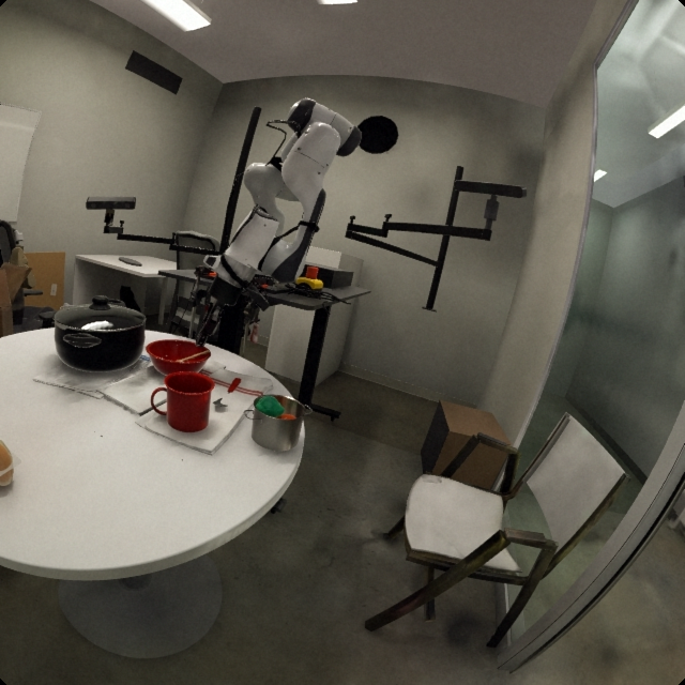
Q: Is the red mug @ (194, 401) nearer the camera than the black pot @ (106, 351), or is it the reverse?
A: red mug
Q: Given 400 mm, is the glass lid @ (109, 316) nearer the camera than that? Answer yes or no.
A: no
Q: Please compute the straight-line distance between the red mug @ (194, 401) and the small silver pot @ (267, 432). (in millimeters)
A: 132
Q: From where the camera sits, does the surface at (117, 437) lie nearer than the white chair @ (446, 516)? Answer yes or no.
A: yes
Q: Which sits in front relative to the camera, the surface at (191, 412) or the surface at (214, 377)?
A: surface at (191, 412)
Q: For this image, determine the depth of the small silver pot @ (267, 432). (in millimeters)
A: 530
